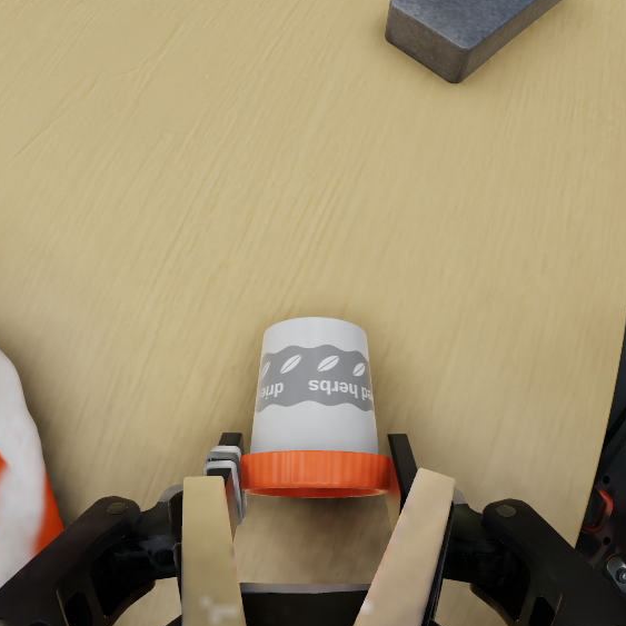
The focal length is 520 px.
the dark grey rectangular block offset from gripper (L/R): Right: 0.062m
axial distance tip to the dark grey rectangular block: 0.094m
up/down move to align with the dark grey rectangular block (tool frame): Up: 0.178m
